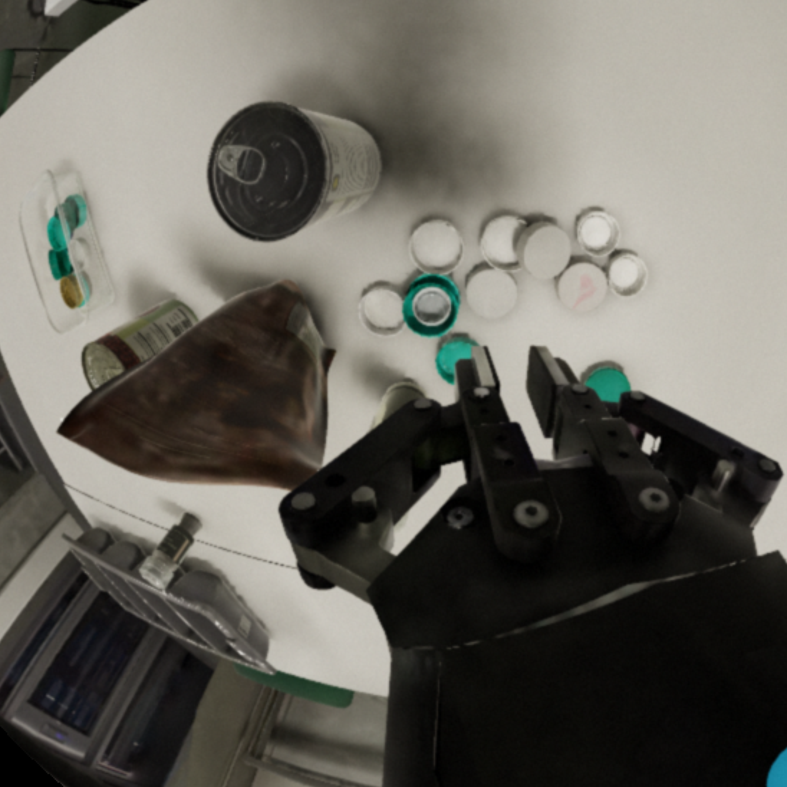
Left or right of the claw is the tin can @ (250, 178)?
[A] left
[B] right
A
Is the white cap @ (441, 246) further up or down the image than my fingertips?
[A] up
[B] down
A
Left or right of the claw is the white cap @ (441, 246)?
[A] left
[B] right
A
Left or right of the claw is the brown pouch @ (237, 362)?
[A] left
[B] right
A
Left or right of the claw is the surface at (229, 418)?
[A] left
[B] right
A
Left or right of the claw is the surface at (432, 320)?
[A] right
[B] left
B
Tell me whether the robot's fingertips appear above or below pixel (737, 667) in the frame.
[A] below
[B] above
B
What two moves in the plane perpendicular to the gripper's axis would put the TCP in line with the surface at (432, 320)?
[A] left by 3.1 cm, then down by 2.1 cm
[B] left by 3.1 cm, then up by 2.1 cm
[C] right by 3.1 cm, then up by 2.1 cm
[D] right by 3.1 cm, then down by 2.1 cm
A
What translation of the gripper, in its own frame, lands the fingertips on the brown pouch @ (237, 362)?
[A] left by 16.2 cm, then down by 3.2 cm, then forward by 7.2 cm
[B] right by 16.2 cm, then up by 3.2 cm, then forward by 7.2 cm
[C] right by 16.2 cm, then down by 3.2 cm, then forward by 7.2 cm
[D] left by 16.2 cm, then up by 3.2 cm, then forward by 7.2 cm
A
